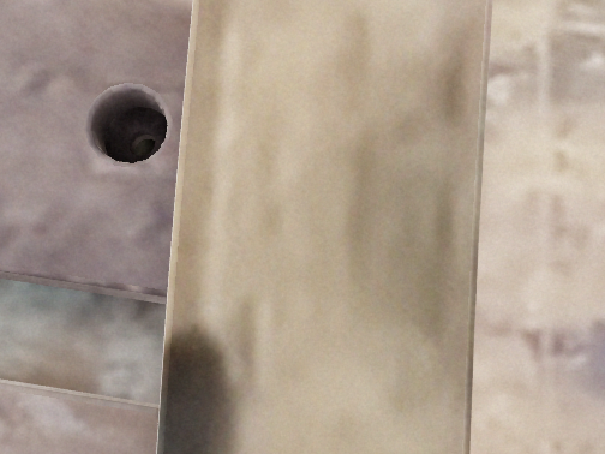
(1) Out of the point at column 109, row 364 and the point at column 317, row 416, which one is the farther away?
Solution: The point at column 109, row 364.
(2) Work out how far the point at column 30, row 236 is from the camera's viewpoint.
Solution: Around 16.7cm.
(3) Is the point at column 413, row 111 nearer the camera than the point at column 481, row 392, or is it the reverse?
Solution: The point at column 413, row 111.
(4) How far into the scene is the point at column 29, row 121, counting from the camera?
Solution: Around 17.2cm.
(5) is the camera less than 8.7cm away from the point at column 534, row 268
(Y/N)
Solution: N.
